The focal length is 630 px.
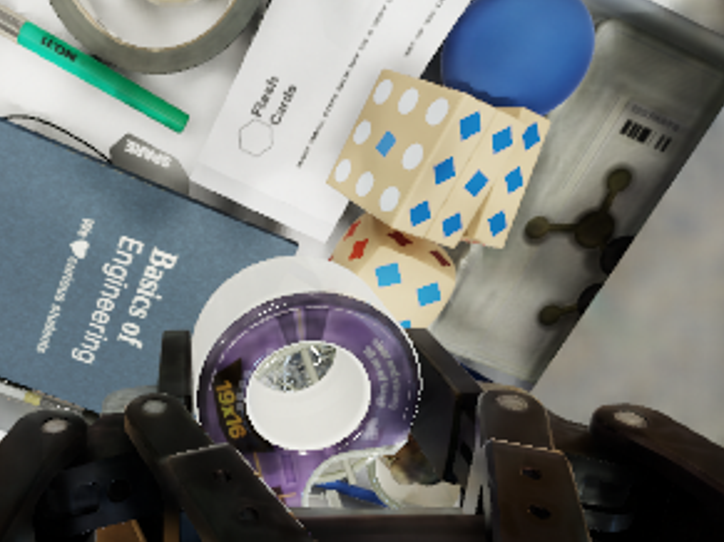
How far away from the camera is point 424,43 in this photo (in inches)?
12.12

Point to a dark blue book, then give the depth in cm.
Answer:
[125,252], 29.9 cm

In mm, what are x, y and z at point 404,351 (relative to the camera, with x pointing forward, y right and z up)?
(148, 6, -19)

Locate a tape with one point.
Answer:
[289,463]

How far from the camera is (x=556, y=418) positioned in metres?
0.139

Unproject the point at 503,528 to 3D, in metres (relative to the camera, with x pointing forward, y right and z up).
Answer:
(0.089, 0.016, -0.034)

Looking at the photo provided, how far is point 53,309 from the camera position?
29.4cm

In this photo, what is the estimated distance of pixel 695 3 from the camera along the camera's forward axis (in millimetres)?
313

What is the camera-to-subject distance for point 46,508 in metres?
0.103

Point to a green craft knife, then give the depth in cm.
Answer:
(58, 48), 28.1 cm

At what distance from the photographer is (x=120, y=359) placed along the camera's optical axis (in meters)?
0.312

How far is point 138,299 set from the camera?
0.307 meters

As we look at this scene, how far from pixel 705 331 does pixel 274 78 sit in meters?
0.191

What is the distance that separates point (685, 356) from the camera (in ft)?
0.831

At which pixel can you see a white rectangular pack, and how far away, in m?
[287,103], 0.300 m
